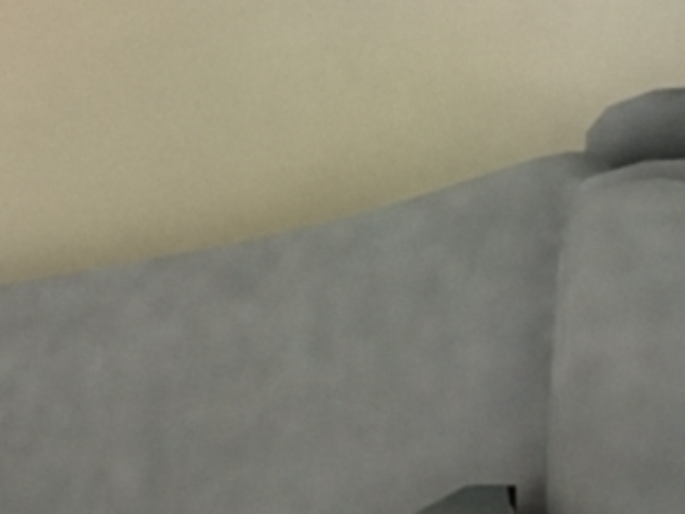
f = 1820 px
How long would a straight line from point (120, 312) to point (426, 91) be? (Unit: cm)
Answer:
Roughly 4.0 centimeters in a straight line.
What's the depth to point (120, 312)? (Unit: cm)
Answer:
Maybe 13.7 centimeters.
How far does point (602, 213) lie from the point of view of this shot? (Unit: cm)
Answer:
Close to 9.7 centimeters.
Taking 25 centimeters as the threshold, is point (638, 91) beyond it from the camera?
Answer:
No
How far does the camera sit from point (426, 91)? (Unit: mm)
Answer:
Roughly 163 millimeters from the viewpoint.
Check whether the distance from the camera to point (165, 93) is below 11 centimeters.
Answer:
No
